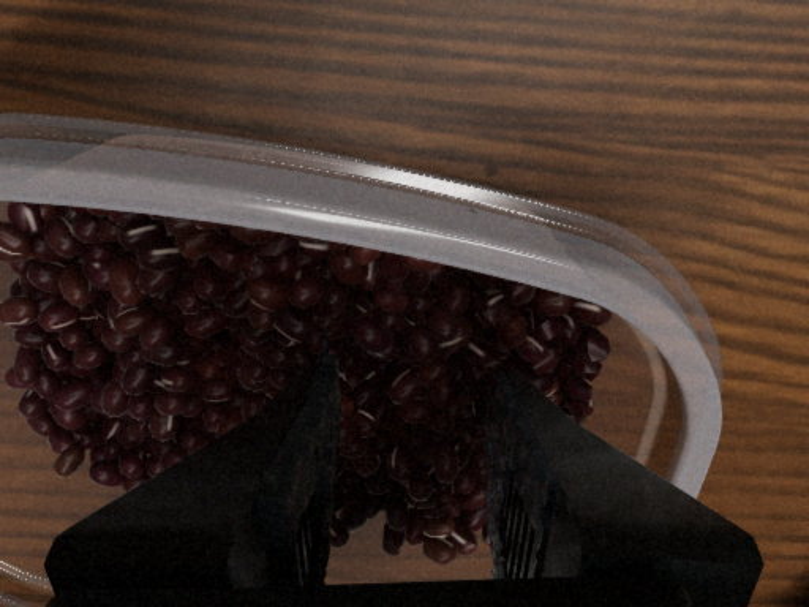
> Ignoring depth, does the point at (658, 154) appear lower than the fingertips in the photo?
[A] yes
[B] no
B
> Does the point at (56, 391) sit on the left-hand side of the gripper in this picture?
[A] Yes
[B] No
A
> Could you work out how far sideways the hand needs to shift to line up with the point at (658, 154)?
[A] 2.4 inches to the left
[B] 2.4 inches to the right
B
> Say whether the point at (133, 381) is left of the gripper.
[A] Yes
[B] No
A
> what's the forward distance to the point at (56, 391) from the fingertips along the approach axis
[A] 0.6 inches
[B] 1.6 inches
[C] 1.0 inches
A
